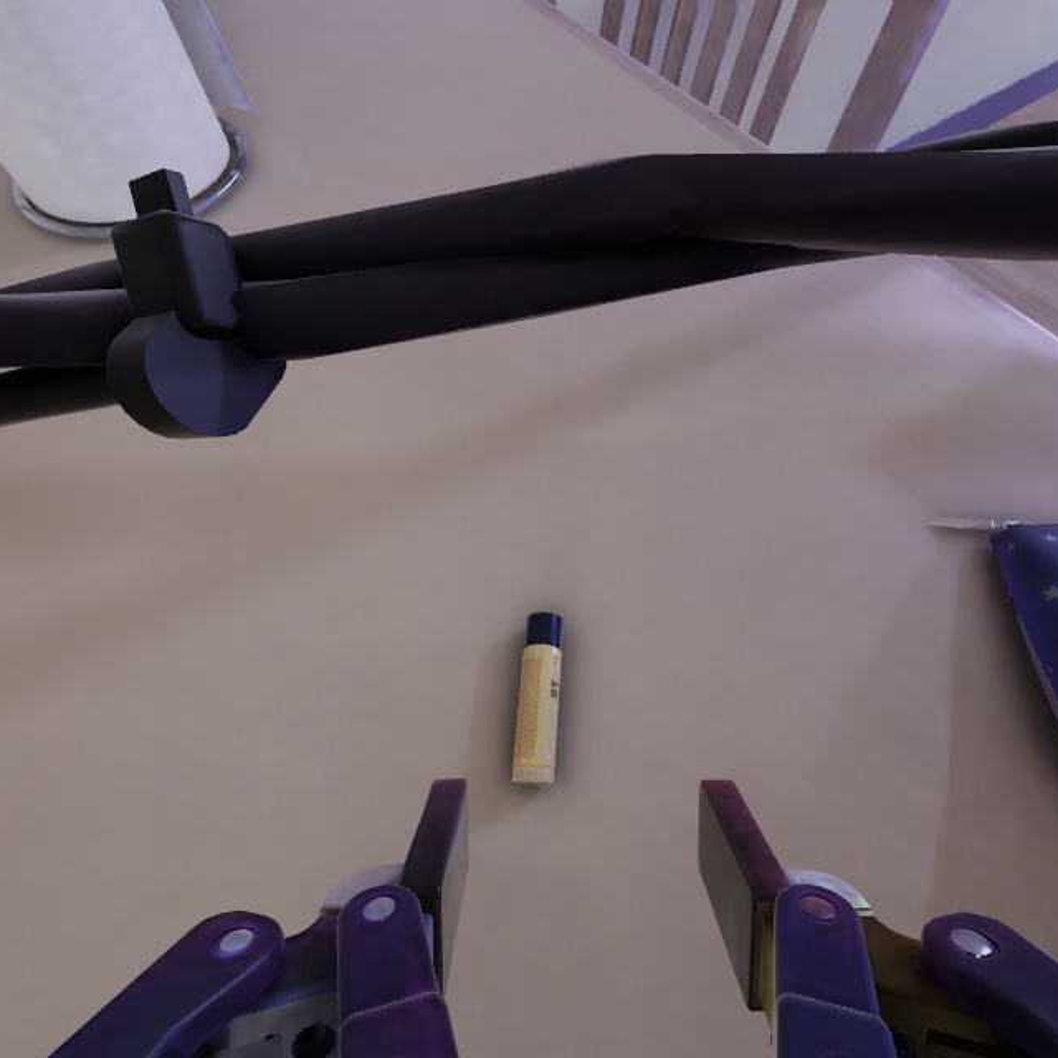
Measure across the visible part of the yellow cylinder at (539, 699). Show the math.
Actual size: about 5.4 cm
Endpoints: (532, 783), (544, 644)
Size in pixels = sqrt((544 - 532)^2 + (783 - 644)^2) = 140 px
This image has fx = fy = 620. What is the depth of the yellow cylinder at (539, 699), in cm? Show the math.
Depth = focal length * actual size / size in pixels = 620 * 5.4 / 140 = 23.9 cm
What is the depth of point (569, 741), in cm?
25.6
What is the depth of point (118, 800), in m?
0.243
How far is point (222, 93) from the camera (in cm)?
45.1
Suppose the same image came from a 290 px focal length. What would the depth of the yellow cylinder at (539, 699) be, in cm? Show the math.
Depth = focal length * actual size / size in pixels = 290 * 5.4 / 140 = 11.2 cm
